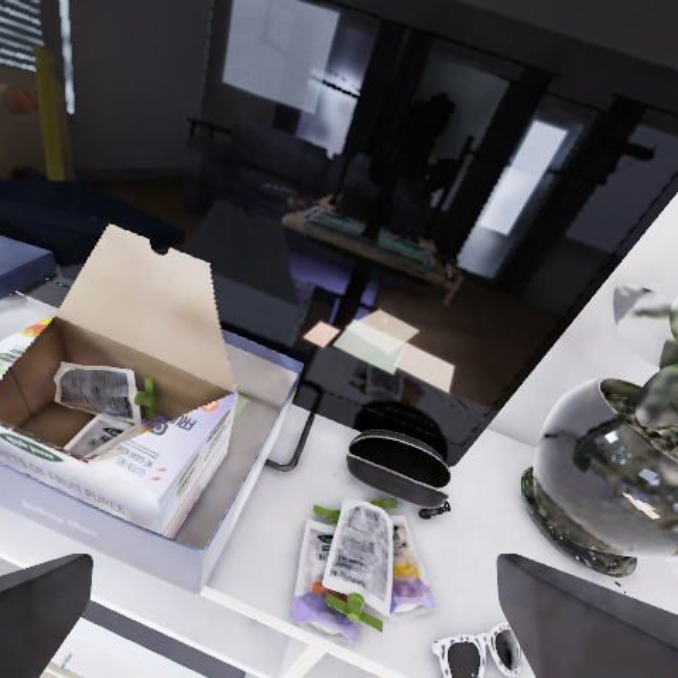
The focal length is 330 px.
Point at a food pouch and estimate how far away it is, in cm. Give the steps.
Pixel: (367, 527)
Edge pixels: (328, 556), (392, 571)
Span in the image = sqrt((392 - 328)^2 + (571 - 556)^2) = 66 px
Actual span ≈ 7.8 cm
Depth = focal length * actual span / span in the image = 330 * 7.8 / 66 = 39.0 cm
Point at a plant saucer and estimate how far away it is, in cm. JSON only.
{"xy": [595, 562], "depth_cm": 51.7}
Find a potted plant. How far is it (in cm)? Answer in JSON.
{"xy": [619, 499], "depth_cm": 42.3}
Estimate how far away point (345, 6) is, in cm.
31.1
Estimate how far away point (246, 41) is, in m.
0.34
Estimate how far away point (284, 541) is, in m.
0.41
